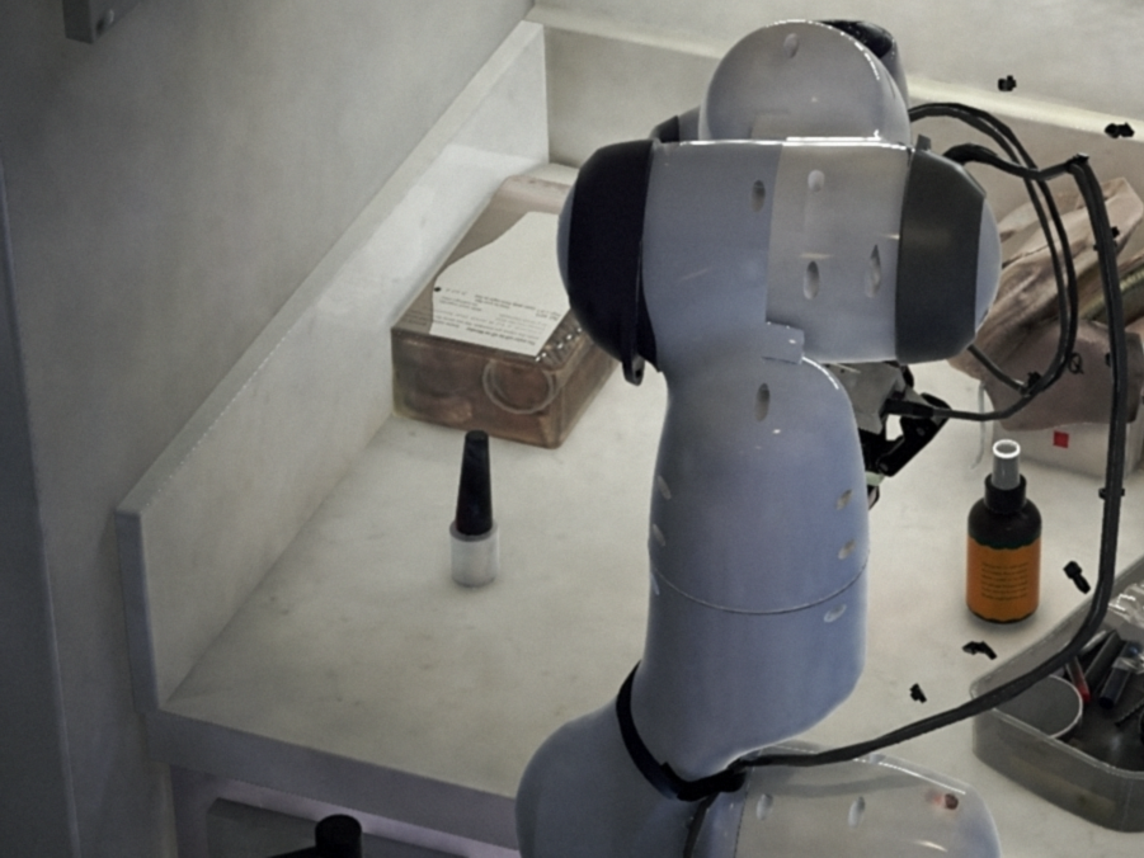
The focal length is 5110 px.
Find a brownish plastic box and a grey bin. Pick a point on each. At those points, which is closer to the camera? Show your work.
Brownish plastic box: pixel (570, 392), depth ≈ 342.0 cm
Grey bin: pixel (1097, 790), depth ≈ 309.7 cm
Comparison: 309.7 < 342.0
Closer to the camera: grey bin
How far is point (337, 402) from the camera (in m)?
3.376
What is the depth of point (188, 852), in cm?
330.4
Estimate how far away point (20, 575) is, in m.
3.059
